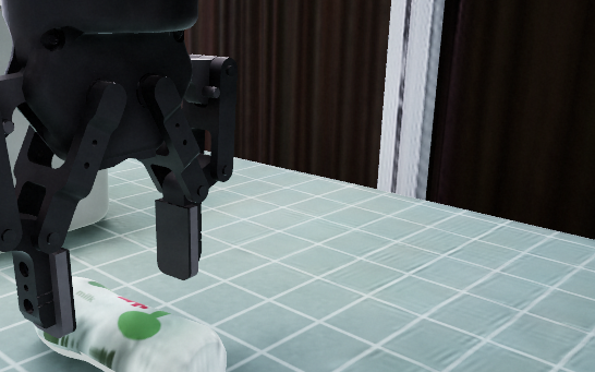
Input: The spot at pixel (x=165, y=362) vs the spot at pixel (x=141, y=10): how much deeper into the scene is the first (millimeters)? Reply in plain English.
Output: My estimate is 37 millimetres.
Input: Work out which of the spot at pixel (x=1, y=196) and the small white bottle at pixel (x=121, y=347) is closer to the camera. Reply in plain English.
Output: The nearer one is the spot at pixel (x=1, y=196).
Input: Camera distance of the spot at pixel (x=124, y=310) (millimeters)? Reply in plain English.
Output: Close to 297 millimetres.
